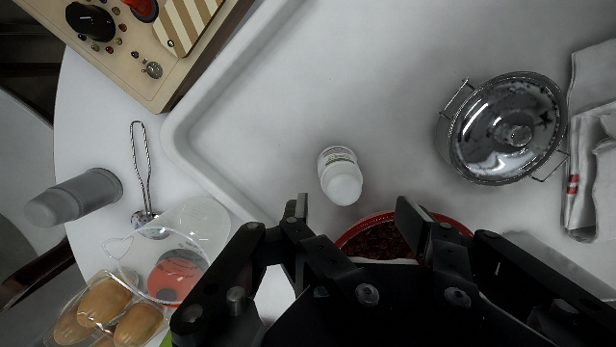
lens-to-small steel pot seen at (458,100) distance: 0.213 metres.
point (584,115) or the clear measuring cup seen at (186,234) in front: The clear measuring cup seen at (186,234).
the metal kitchen utensil seen at (138,213) distance from lens: 0.275 metres.
closer: the pot lid seen at (490,151) or point (191,146): The pot lid seen at (490,151).
farthest of the small white container seen at (339,184) and point (425,121): Point (425,121).
direct distance the grey shaker seen at (48,209)–the small steel pot seen at (458,100): 0.375 metres.
the grey shaker seen at (48,209) depth: 0.207 metres.
